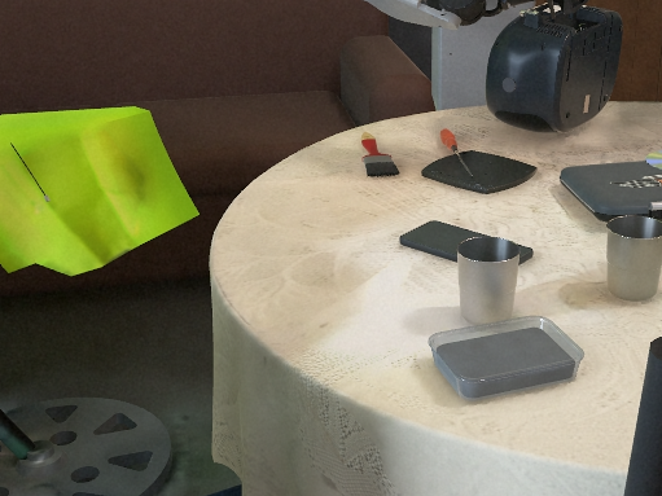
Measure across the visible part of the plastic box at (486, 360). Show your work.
Real size ≈ 14.1 cm
Edges: (439, 370), (574, 343)
Size in pixels = √((574 − 439)² + (370 − 343)²) = 138 px
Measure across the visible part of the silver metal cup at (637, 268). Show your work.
Real size ≈ 10.2 cm
Edges: (637, 216), (637, 301)
Size in pixels = 301 − 216 = 85 px
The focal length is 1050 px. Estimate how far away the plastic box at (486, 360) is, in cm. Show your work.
Distance from the camera = focal length × real size / size in pixels = 1050 × 14.1 / 138 = 107.3 cm
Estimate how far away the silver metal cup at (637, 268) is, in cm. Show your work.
Distance from the camera = focal length × real size / size in pixels = 1050 × 10.2 / 85 = 126.0 cm
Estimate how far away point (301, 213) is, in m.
1.461
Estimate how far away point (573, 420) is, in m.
0.987
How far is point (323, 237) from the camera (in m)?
1.383
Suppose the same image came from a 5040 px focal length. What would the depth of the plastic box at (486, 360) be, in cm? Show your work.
Distance from the camera = focal length × real size / size in pixels = 5040 × 14.1 / 138 = 515.0 cm
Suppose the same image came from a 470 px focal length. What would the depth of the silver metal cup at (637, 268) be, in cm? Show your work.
Distance from the camera = focal length × real size / size in pixels = 470 × 10.2 / 85 = 56.4 cm
